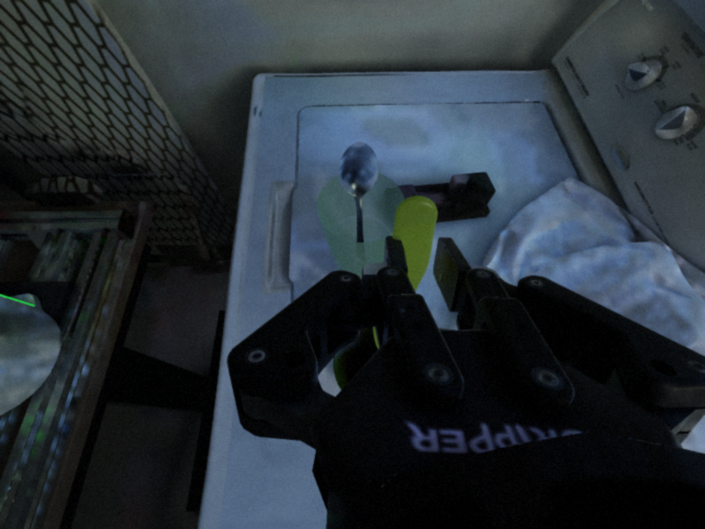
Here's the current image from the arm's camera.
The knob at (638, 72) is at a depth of forty-five centimetres.
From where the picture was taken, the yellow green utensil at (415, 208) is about fifteen centimetres away.
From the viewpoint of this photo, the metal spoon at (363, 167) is thirty centimetres away.
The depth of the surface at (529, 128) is fifty-five centimetres.
